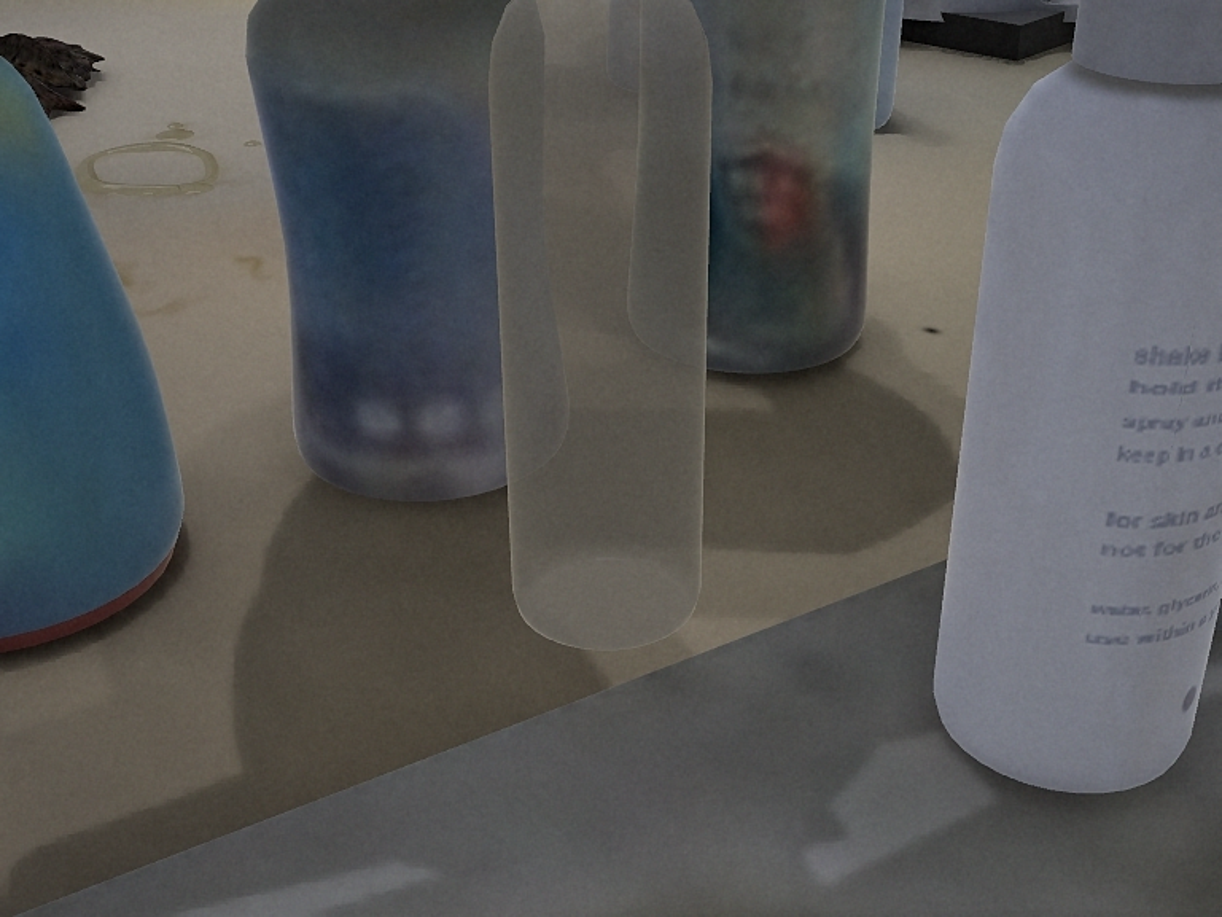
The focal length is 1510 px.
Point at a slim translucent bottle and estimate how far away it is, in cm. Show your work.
Pixel: (600, 427)
Edge pixels: (499, 324), (706, 324)
Apparent size = 706 − 499 = 207 px
True size ≈ 2.6 cm
Distance from the camera = focal length × true size ÷ apparent size = 1510 × 2.6 ÷ 207 = 19.0 cm
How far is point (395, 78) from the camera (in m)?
0.34
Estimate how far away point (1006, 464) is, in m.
0.19
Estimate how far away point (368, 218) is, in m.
0.36
